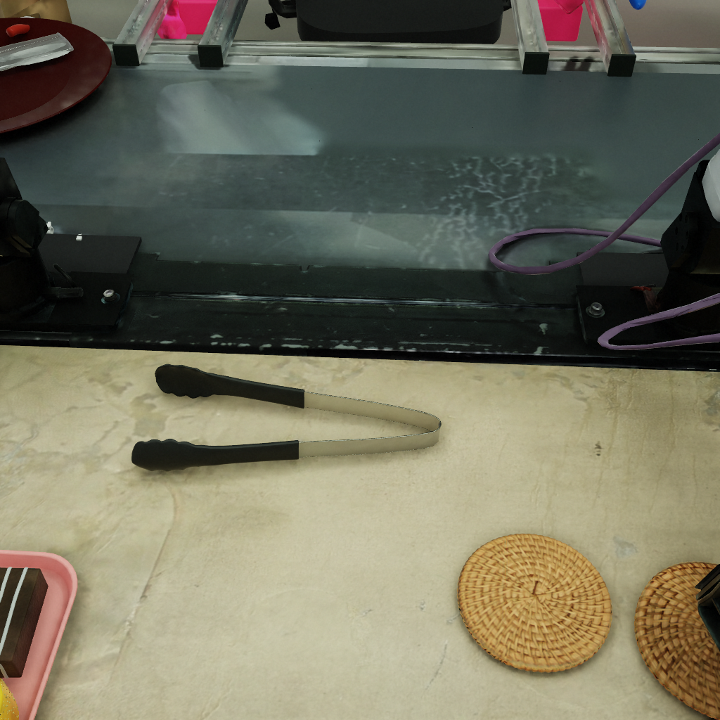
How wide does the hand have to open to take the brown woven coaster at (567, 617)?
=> ~4.0 in
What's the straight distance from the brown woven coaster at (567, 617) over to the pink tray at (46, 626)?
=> ~13.4 in
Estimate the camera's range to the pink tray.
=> ~21.6 in
